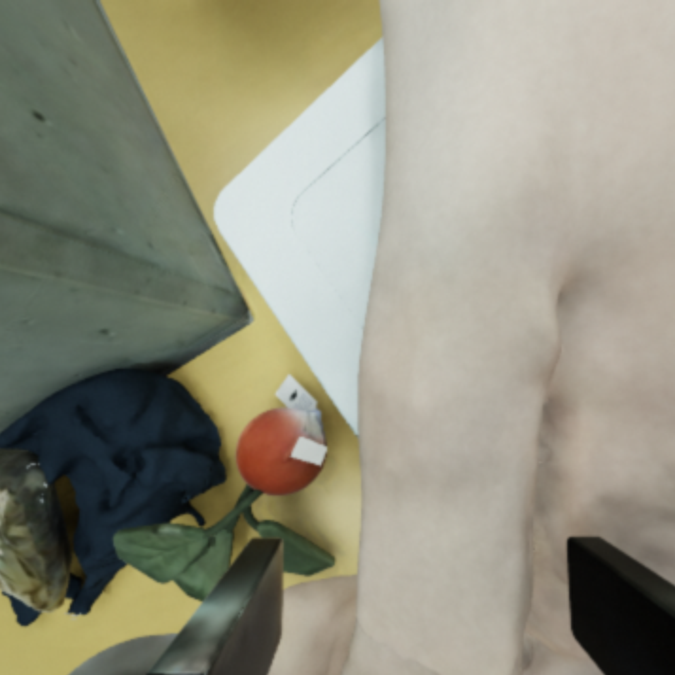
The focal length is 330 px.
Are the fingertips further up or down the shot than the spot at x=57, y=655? Up.
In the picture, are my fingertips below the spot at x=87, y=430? Yes.
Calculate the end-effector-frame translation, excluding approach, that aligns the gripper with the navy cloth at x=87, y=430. 26.3 cm to the left, 0.7 cm up.
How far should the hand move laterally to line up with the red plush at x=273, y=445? 8.6 cm to the left.
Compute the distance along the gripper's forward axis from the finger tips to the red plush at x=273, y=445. 18.2 cm.
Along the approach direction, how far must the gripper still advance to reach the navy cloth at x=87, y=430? 21.9 cm.
